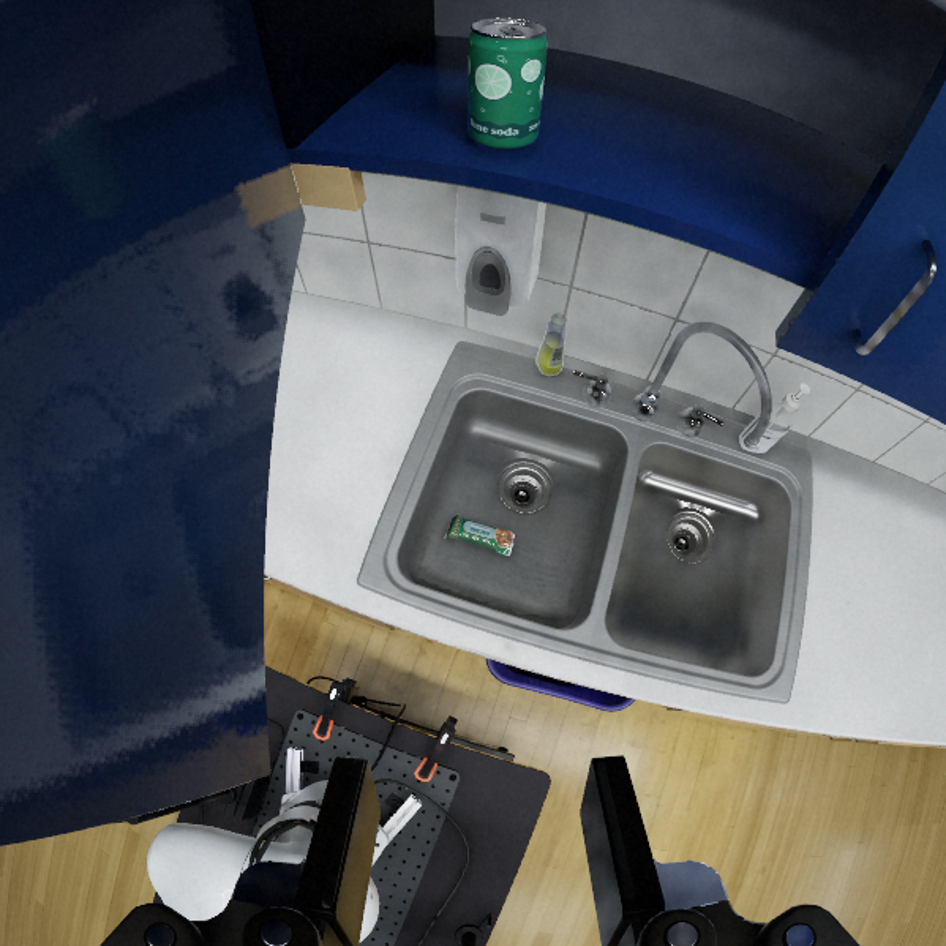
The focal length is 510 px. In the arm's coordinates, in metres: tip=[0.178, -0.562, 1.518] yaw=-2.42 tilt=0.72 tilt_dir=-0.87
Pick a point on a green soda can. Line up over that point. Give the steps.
Green soda can: at (501, 125)
Spot straight below the gripper: (472, 693)
Gap right in the image ≈ 0.017 m
Gap up in the image ≈ 0.394 m
Image right, in the arm's axes = (cos(yaw), sin(yaw)) = (cos(-2.42), sin(-2.42)) = (-0.751, -0.661)
Image up, in the arm's axes = (-sin(yaw), cos(yaw)) = (0.661, -0.751)
Move = gap right · image right + gap up · image up = 0.017 · (-0.751, -0.661) + 0.394 · (0.661, -0.751) = (0.248, -0.307) m
Goal = tip + move = (0.178, -0.562) + (0.248, -0.307) = (0.426, -0.869) m
Length of the move = √(0.248² + (-0.307)²) = 0.395 m
Lined up before moving (within 0.02 m)? 0.395 ≥ 0.02, so no
